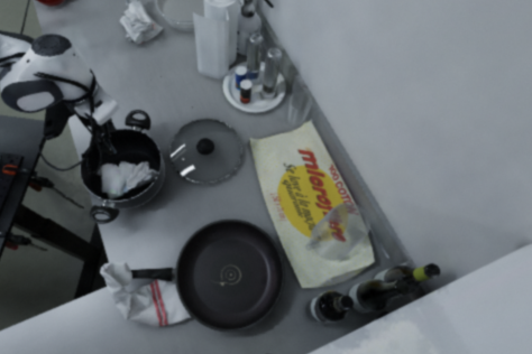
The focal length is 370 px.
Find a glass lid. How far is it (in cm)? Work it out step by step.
Position in the image: (195, 145)
Edge pixels: (169, 151), (242, 151)
Size in the image = 242 - 169 = 73 px
True size ≈ 24.7 cm
Distance = focal length * true size / size in the image = 370 * 24.7 / 73 = 125.2 cm
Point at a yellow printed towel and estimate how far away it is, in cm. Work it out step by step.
Position in the image: (286, 166)
Edge pixels: (271, 220), (347, 189)
Size in the image = sqrt((347 - 271)^2 + (220 - 189)^2) = 82 px
True size ≈ 26.8 cm
Distance = focal length * true size / size in the image = 370 * 26.8 / 82 = 120.9 cm
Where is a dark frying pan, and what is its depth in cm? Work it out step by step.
Position in the image: (240, 289)
Edge pixels: (189, 237), (246, 329)
Size in the image = sqrt((246 - 189)^2 + (329 - 237)^2) = 108 px
True size ≈ 30.0 cm
Distance = focal length * true size / size in the image = 370 * 30.0 / 108 = 102.8 cm
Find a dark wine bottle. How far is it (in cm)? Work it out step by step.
Position in the image: (379, 292)
Edge pixels: (373, 279), (383, 308)
Size in the image = sqrt((383 - 373)^2 + (308 - 279)^2) = 31 px
True size ≈ 7.3 cm
Distance = focal length * true size / size in the image = 370 * 7.3 / 31 = 87.1 cm
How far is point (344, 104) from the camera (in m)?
1.069
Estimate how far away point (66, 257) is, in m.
2.024
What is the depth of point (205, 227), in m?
1.096
